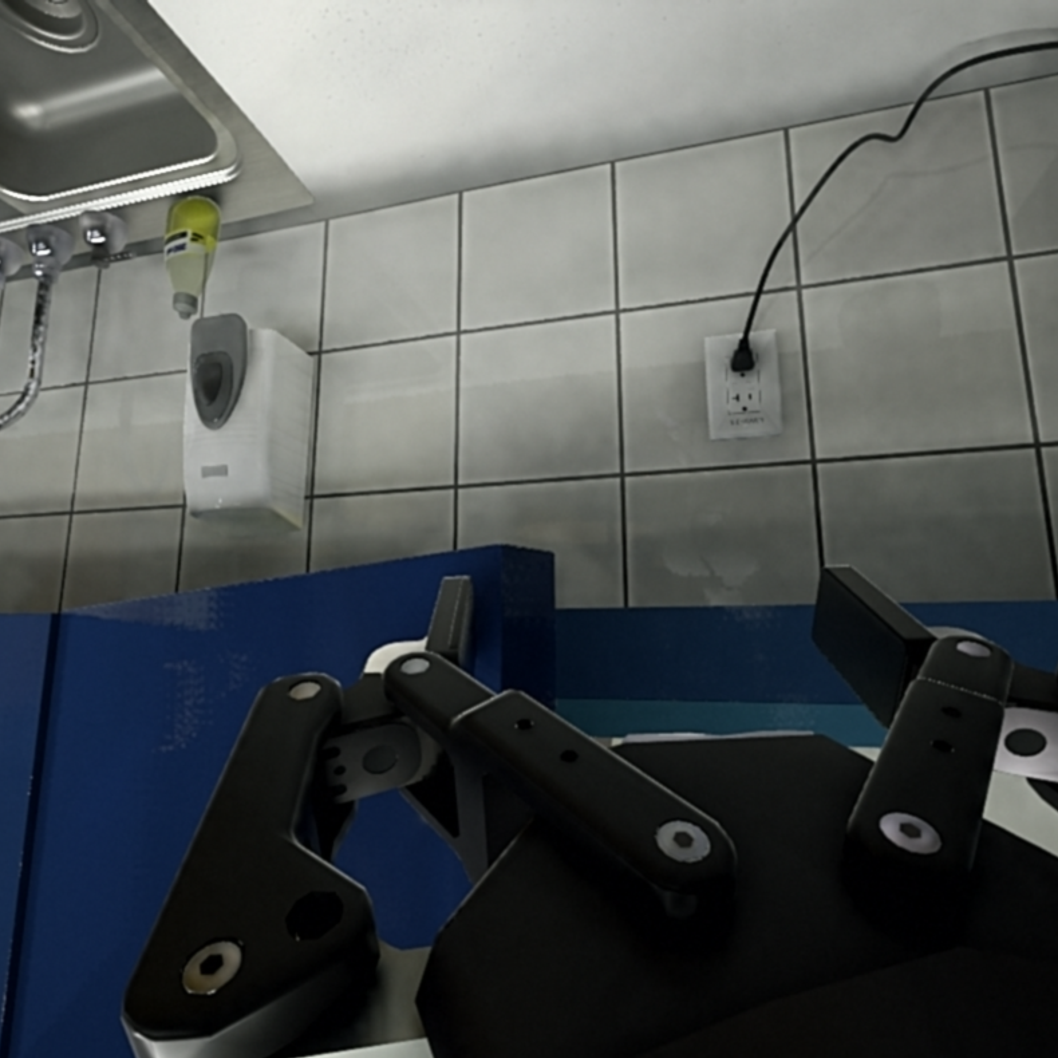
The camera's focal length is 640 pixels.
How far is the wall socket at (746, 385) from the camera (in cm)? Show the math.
True span ≈ 7.5 cm
Endpoints: (707, 388), (779, 383)
Span in pixels = √((779 - 707)² + (388 - 383)²) = 72 px
Depth = focal length · true span / span in pixels = 640 · 7.5 / 72 = 66.7 cm
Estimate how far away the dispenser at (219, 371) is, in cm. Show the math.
True span ≈ 14.4 cm
Endpoints: (219, 312), (219, 428)
Span in pixels = 428 - 312 = 116 px
Depth = focal length · true span / span in pixels = 640 · 14.4 / 116 = 79.4 cm
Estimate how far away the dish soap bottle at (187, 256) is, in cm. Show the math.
True span ≈ 13.1 cm
Endpoints: (183, 291), (197, 195)
Span in pixels = √((197 - 183)² + (291 - 195)²) = 97 px
Depth = focal length · true span / span in pixels = 640 · 13.1 / 97 = 86.4 cm
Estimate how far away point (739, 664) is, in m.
0.342
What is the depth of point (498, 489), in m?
0.763
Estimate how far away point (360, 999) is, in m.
0.069
